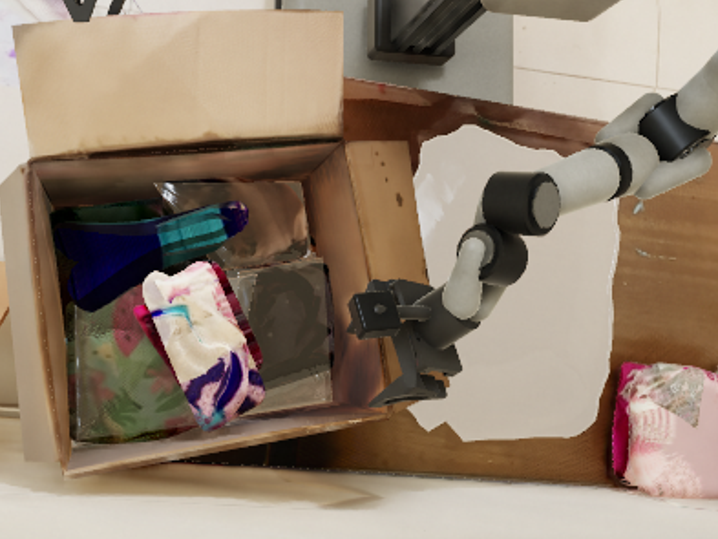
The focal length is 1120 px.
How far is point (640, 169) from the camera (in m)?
1.250
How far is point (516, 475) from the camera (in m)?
1.681
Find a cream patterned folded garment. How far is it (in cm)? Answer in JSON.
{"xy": [187, 320], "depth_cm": 120.7}
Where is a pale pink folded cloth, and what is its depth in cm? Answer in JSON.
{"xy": [662, 406], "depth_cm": 168.4}
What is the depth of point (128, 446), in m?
1.262
